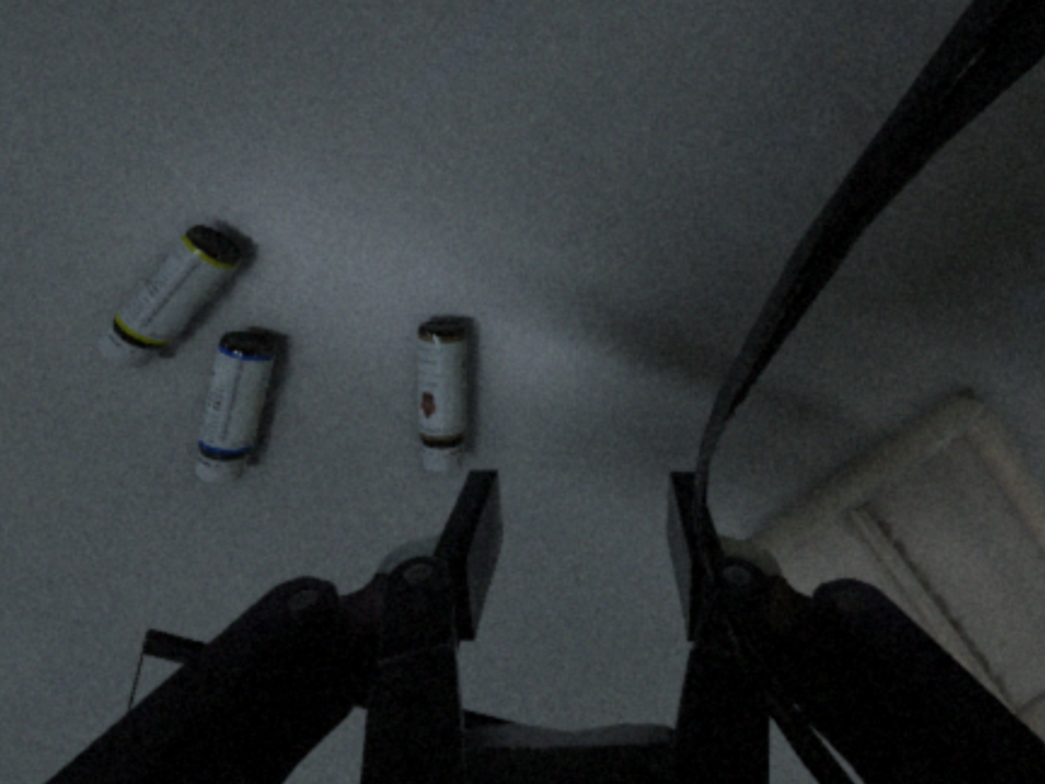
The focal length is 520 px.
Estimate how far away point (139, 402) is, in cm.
27.7
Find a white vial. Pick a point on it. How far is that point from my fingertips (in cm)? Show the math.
Where the fingertips would meet: at (584, 498), depth: about 14.7 cm
White vial: at (448, 373), depth: about 26.1 cm
Ahead = object depth - fingertip depth = 26.1 - 14.7 = 11.4 cm
Right of the fingertips: about -7.2 cm
Down from the fingertips: about -3.3 cm
Total distance = sqrt(ahead^2 + right^2 + down^2) = sqrt(11.4^2 + (-7.2)^2 + (-3.3)^2) = 13.9 cm
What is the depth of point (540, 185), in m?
0.262
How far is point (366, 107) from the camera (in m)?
0.248
